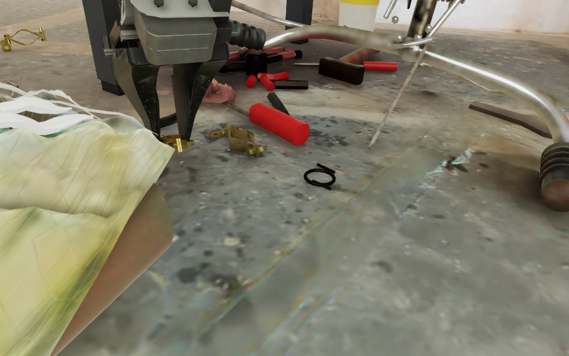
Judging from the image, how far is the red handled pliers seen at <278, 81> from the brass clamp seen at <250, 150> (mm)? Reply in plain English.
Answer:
Straight-line distance, the red handled pliers seen at <278, 81> to the brass clamp seen at <250, 150>: 228 mm.
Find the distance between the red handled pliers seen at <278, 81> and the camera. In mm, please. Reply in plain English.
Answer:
The red handled pliers seen at <278, 81> sits 586 mm from the camera.
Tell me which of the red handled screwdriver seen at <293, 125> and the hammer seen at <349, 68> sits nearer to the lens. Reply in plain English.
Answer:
Of the red handled screwdriver seen at <293, 125> and the hammer seen at <349, 68>, the shallower in depth is the red handled screwdriver.
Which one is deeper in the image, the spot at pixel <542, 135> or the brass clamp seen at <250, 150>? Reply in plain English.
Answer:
In terms of distance to the camera, between the brass clamp seen at <250, 150> and the spot at pixel <542, 135> the larger belongs to the spot at pixel <542, 135>.
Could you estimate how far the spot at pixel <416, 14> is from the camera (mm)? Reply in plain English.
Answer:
The depth of the spot at pixel <416, 14> is 480 mm.
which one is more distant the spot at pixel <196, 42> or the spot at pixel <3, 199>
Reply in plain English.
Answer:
Of the spot at pixel <196, 42> and the spot at pixel <3, 199>, the one with the larger depth is the spot at pixel <196, 42>.
